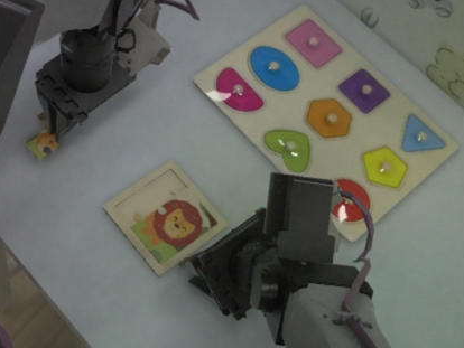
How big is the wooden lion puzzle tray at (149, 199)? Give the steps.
Actual size ≈ 10.9 cm
Edge pixels: (138, 182), (193, 251)
Size in pixels = sqrt((193 - 138)^2 + (251 - 182)^2) = 88 px
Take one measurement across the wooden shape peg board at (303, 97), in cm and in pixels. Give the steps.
Actual size ≈ 29.6 cm
Edge pixels: (243, 43), (407, 193)
Size in pixels = sqrt((407 - 243)^2 + (193 - 43)^2) = 222 px
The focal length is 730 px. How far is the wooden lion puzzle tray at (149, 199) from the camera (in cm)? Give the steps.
Depth = focal length * actual size / size in pixels = 730 * 10.9 / 88 = 90.4 cm
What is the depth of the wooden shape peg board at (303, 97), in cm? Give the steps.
Depth = focal length * actual size / size in pixels = 730 * 29.6 / 222 = 97.3 cm
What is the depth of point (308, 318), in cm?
52.7
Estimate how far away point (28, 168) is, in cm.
88.7
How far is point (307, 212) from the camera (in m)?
0.636
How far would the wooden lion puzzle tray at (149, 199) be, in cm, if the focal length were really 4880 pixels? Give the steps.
Depth = focal length * actual size / size in pixels = 4880 * 10.9 / 88 = 604.5 cm
